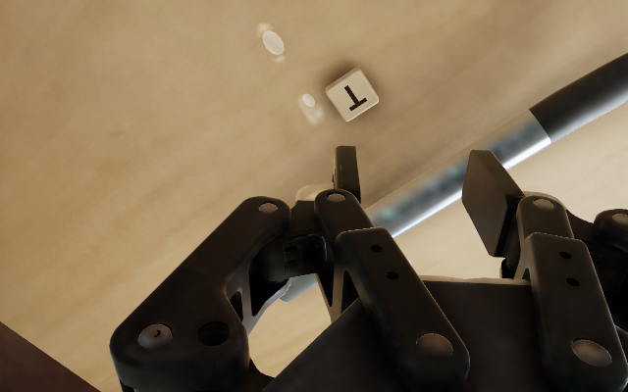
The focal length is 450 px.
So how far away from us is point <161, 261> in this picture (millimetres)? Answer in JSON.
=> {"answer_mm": 269}
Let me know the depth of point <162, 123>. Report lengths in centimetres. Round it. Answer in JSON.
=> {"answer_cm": 23}
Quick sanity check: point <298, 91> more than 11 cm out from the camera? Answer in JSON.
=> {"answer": true}
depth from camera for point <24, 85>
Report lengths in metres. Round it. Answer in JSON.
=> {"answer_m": 0.22}
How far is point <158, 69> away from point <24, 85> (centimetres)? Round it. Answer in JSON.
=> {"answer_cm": 7}
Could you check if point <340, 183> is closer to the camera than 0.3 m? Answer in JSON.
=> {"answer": true}
